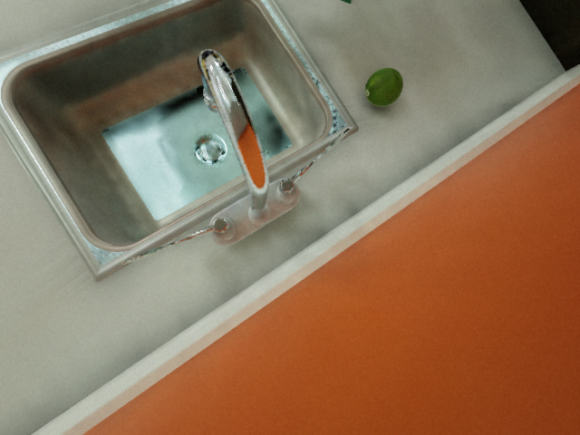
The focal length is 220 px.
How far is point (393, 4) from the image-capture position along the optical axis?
440mm

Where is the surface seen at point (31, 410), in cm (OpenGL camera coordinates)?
(-33.3, -24.9, -28.1)

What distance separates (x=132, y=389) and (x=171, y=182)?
34.6 cm

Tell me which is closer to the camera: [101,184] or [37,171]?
[37,171]

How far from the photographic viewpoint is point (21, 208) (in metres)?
0.304

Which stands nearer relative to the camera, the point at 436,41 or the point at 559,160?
the point at 559,160

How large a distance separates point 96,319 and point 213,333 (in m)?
0.204

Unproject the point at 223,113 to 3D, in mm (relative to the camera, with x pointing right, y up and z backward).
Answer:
(-36, 57, -119)

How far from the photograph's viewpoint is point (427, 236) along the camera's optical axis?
0.160 m

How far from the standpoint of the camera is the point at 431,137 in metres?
0.418

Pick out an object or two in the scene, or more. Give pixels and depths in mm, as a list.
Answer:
- faucet handle (288, 187): 296 mm
- faucet spout (244, 137): 122 mm
- green lime (387, 92): 362 mm

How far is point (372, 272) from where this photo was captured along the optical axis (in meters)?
0.160

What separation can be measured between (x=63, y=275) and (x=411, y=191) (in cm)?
48.5

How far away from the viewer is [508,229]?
0.367ft

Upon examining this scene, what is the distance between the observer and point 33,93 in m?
0.348

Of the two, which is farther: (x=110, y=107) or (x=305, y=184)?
(x=110, y=107)

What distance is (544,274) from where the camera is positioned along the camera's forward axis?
3.03 inches

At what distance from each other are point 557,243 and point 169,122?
1.834ft
